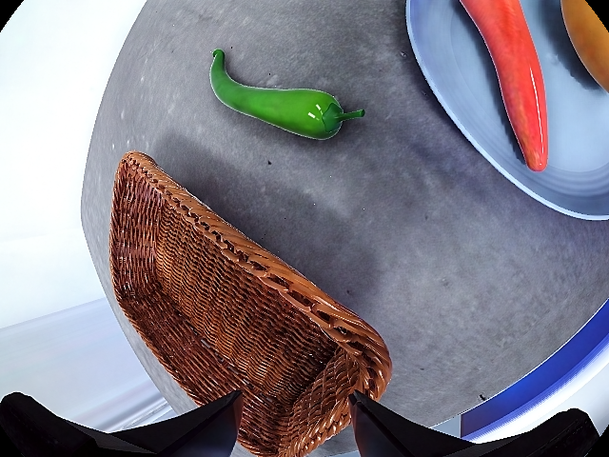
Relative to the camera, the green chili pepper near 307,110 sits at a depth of 12.9 cm.
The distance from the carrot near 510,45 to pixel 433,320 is 16.8 cm.
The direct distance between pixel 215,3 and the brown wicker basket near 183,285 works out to 32.7 cm.
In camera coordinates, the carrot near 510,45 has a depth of 7.0 cm.
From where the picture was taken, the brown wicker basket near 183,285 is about 24.2 cm away.
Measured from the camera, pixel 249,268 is 12.0 cm away.
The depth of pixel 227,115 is 19.7 cm.
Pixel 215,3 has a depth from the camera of 19.2 cm.
